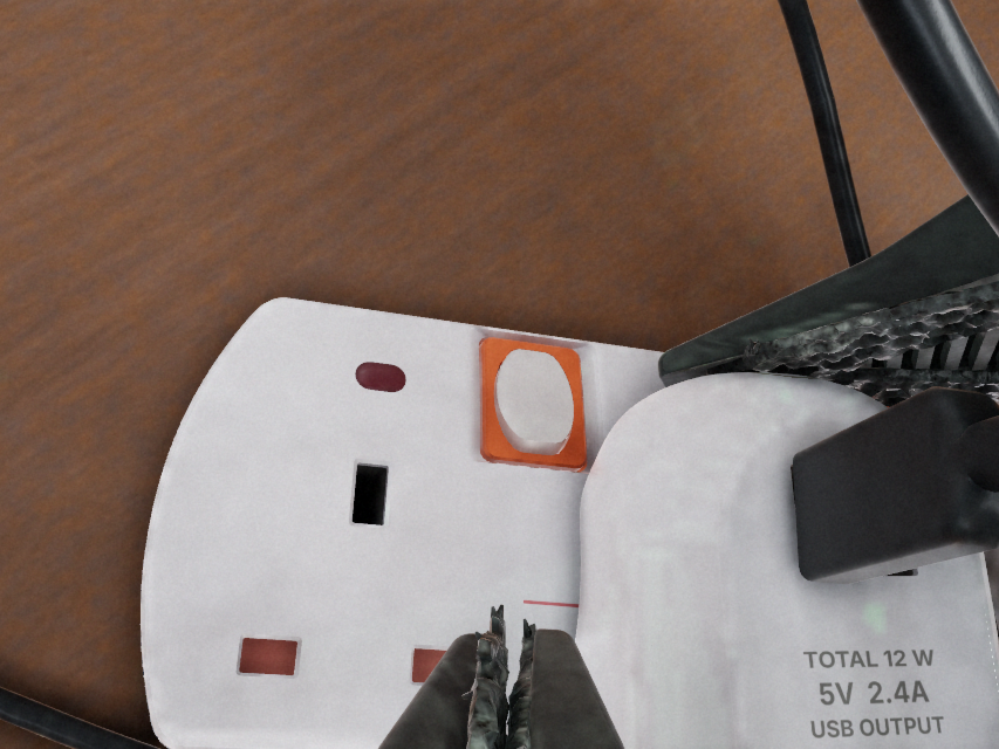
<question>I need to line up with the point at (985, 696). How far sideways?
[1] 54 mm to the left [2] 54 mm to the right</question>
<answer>2</answer>
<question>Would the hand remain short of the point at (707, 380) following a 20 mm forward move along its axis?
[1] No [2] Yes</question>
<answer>2</answer>
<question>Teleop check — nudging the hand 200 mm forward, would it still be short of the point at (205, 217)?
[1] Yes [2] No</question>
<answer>2</answer>
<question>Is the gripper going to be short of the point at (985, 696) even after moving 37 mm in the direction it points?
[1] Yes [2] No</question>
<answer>2</answer>
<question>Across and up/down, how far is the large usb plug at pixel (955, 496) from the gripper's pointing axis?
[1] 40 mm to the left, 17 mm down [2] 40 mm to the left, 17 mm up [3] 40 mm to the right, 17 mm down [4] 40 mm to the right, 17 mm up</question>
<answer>4</answer>
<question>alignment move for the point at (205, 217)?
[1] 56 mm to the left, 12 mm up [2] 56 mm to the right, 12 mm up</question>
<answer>1</answer>
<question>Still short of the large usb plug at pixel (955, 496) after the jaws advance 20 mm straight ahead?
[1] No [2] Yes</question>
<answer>1</answer>
